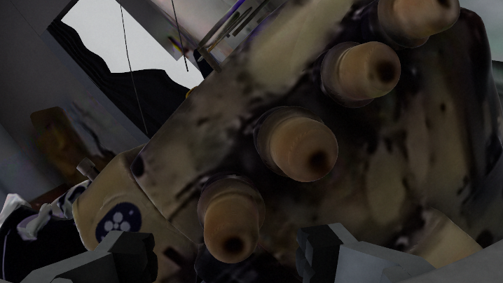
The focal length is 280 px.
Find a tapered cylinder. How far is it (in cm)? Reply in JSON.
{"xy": [231, 197], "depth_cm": 9.9}
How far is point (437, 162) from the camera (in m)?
0.121
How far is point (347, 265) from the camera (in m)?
0.067
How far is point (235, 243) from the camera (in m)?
0.084
